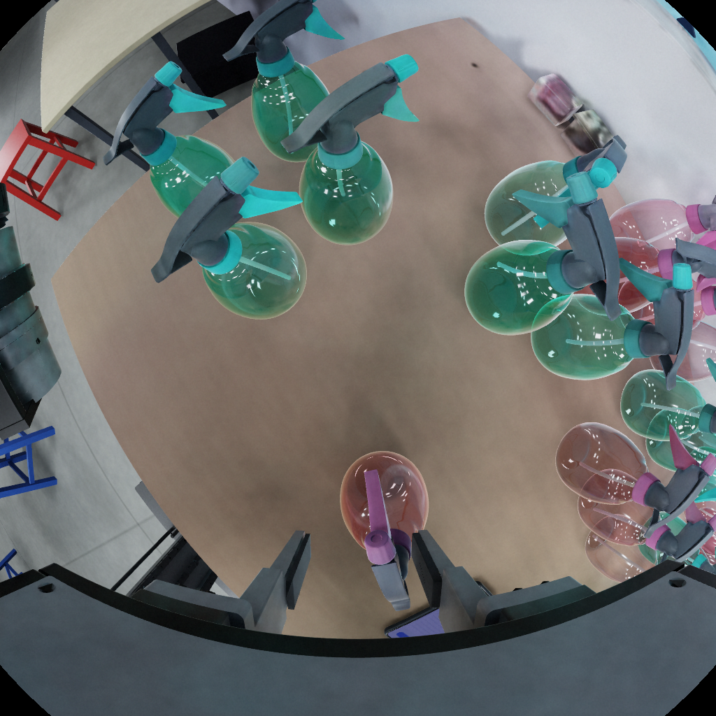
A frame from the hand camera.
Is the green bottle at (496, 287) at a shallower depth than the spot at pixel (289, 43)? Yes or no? Yes
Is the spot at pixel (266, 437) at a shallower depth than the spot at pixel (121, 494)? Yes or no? Yes
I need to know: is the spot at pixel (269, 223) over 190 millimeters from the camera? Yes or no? Yes
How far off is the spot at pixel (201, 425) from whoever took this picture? I'd say 344 millimeters.
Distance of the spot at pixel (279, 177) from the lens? Its depth is about 322 millimeters.
